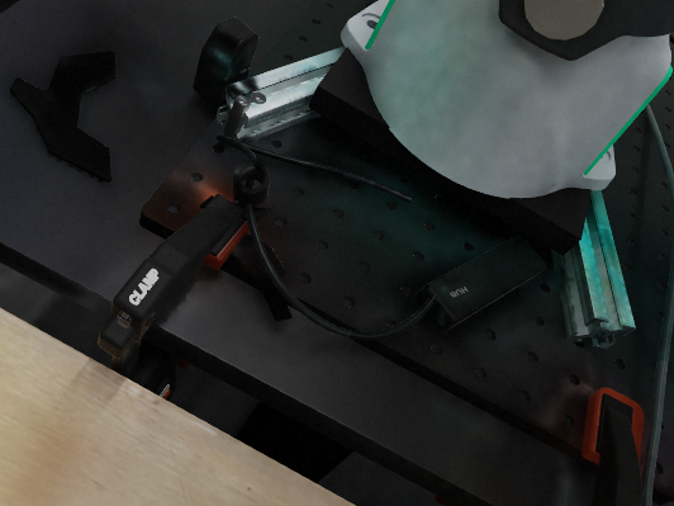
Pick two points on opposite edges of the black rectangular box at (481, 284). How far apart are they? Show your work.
Physical span ≈ 2.6 cm
Edge pixels: (467, 261), (492, 302)
Span in pixels = √((492 - 467)² + (302 - 261)²) = 48 px
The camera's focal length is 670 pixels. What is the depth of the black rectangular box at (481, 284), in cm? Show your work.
Depth = focal length · physical span / span in pixels = 670 · 2.6 / 48 = 36.3 cm
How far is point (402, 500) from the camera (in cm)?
108.3
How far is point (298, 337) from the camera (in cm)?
33.1
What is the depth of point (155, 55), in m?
0.418
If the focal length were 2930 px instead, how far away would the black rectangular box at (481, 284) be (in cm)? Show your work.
Depth = focal length · physical span / span in pixels = 2930 · 2.6 / 48 = 158.7 cm
